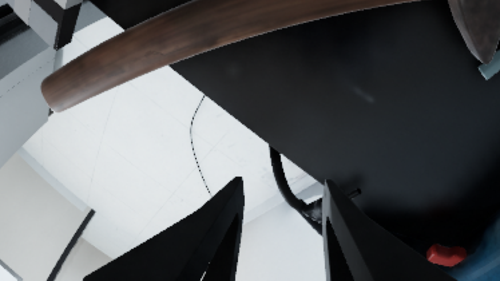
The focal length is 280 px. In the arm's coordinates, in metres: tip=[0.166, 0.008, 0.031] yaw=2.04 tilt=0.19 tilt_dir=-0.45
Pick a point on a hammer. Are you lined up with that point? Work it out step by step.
Hammer: at (260, 3)
Where the gripper would land: (302, 110)
Offset right in the image ≈ -0.019 m
Offset up in the image ≈ 0.065 m
Image right, in the arm's axes = (cos(yaw), sin(yaw)) = (cos(2.04), sin(2.04)) = (-0.452, 0.892)
Image up, in the arm's axes = (-sin(yaw), cos(yaw)) = (-0.892, -0.452)
Move = offset right × image right + offset up × image up = -0.019 × (-0.452, 0.892) + 0.065 × (-0.892, -0.452) = (-0.049, -0.046) m
Goal = tip + move = (0.166, 0.008) + (-0.049, -0.046) = (0.117, -0.038) m
Length of the move = √((-0.049)² + (-0.046)²) = 0.067 m
Lined up (within 0.02 m)? 0.067 ≥ 0.02, so no
